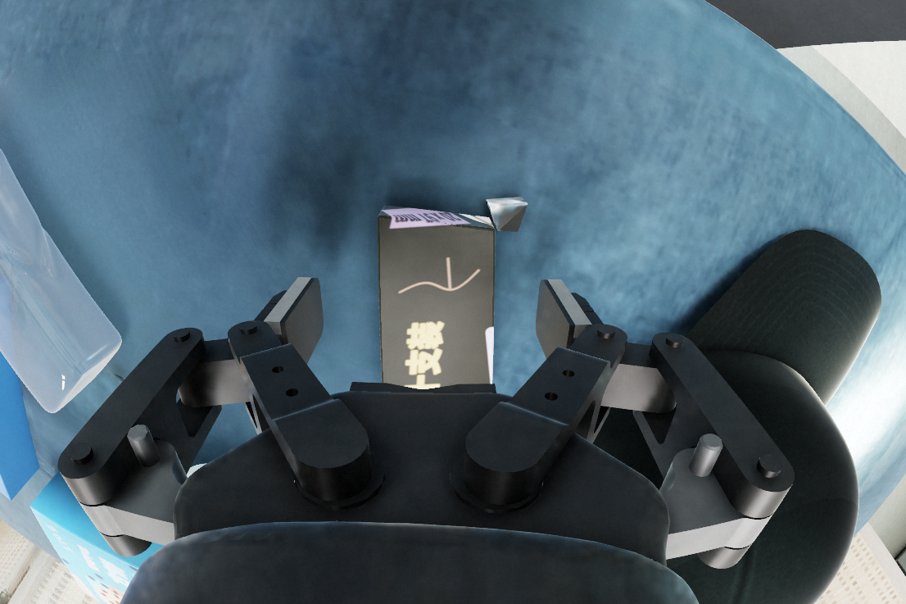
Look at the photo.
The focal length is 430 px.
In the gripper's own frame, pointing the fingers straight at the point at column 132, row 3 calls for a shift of 13.8 centimeters to the left and 13.0 centimeters up.
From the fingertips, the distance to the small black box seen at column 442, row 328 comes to 1.8 centimeters.
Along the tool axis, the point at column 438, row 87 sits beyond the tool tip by 2.9 centimeters.
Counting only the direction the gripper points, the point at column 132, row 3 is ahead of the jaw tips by 3.0 centimeters.
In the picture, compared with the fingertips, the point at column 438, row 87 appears higher.
